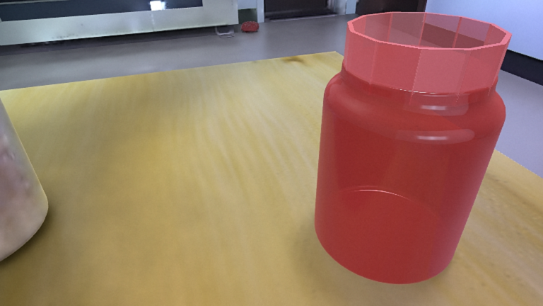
The distance between the lens and the red jar near (x=445, y=122) is 9.7 cm.
The estimated depth of the spot at (x=204, y=258) from the camera is 14.3 cm.
From the lens, the spot at (x=291, y=292) is about 12.9 cm away.
